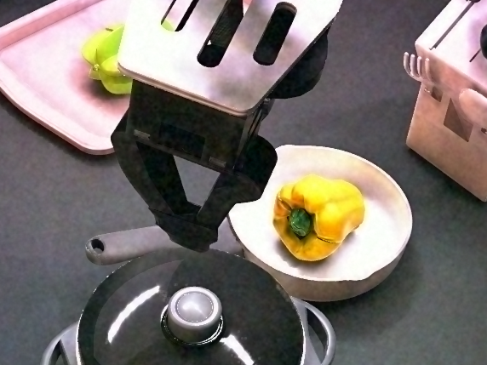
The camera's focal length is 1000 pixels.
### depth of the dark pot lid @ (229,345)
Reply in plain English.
Somewhere near 49.6 centimetres.

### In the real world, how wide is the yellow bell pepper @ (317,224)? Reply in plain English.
My estimate is 5.5 centimetres.

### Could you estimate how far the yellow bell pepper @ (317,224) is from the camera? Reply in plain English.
Close to 59.5 centimetres.

